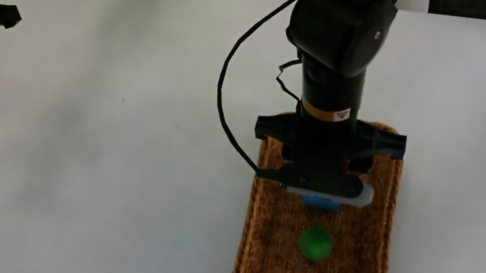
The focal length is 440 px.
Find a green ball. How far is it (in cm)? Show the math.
Location: (319, 240)
Endpoints: (299, 243), (332, 243)
Size in pixels = 332 − 299 = 33 px
Physical size ≈ 4.3 cm
Depth = focal length × physical size / size in pixels = 440 × 4.3 / 33 = 57.3 cm
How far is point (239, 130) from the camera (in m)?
0.70
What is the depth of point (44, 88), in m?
0.77
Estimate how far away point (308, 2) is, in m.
0.33
